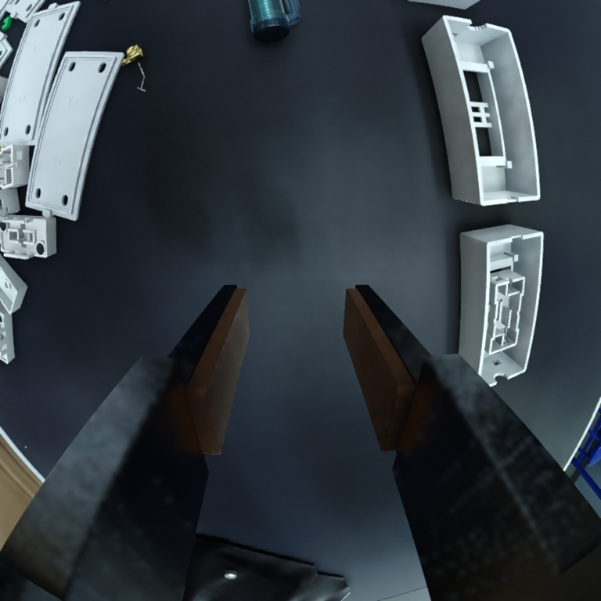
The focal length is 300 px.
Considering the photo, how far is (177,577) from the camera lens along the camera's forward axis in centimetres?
2.5

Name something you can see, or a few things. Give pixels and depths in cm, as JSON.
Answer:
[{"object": "long white plate", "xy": [70, 95], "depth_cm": 8.2}, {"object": "white open housing", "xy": [509, 149], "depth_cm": 10.1}, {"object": "clear blue screwdriver", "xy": [263, 16], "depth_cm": 7.1}]

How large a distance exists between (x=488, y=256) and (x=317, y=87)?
0.095 meters

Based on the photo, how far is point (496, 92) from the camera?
0.304 ft

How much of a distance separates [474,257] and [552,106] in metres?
0.110

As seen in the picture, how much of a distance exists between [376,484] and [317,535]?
0.315 feet

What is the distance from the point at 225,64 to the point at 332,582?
514 millimetres

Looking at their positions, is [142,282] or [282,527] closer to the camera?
[142,282]

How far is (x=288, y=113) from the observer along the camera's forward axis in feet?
0.327

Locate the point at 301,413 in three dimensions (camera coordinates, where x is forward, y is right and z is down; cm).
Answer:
(15.3, 0.1, 6.1)

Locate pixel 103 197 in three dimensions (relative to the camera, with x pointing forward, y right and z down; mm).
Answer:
(104, -84, -44)

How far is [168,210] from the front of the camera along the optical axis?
0.110m

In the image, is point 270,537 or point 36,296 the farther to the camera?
point 270,537

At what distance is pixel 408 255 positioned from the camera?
0.125 m

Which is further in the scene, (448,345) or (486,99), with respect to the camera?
(448,345)

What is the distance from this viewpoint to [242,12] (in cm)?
8.0

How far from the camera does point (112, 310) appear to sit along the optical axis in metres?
0.123

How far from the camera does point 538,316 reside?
0.146 meters
